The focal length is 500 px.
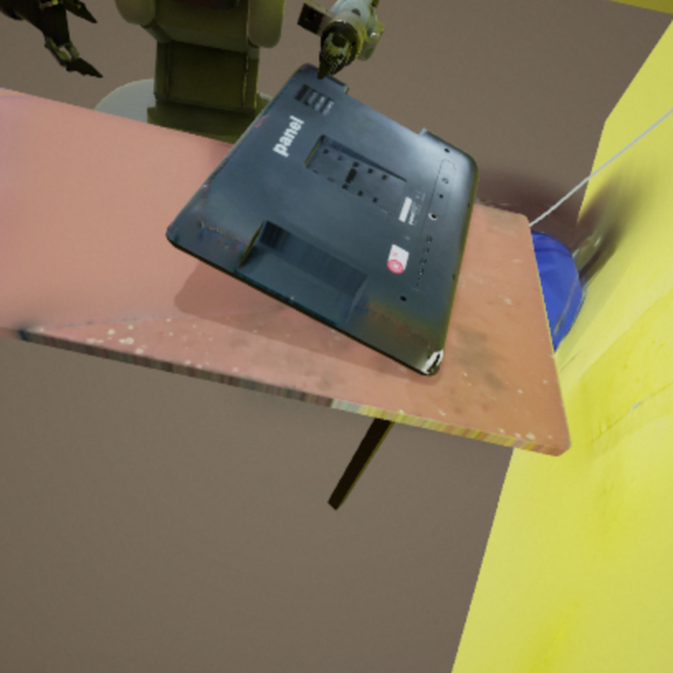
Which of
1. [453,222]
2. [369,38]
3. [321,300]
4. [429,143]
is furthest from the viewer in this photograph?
[369,38]

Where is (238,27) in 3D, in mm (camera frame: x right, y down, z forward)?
(-170, -538, 888)

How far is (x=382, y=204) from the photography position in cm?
67.8

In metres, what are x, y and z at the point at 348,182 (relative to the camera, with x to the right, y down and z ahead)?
(0.015, -0.206, 0.682)

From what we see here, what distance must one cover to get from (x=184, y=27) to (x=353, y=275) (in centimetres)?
60.7

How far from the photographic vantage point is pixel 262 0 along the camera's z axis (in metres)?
0.82

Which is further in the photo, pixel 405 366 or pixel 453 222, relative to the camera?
pixel 453 222

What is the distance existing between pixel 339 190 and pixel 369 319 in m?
0.19

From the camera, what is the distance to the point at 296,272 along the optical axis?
592 mm

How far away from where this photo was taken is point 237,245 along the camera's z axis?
548mm

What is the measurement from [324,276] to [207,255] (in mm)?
140

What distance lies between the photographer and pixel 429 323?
0.59 meters

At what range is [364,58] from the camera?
969 mm

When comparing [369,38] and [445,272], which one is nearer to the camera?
[445,272]

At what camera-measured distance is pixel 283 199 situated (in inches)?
23.77

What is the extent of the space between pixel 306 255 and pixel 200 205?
0.13m

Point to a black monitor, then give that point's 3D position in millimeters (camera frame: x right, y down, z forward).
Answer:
(293, 195), at (-52, -170, 614)

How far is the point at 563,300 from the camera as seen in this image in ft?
3.93
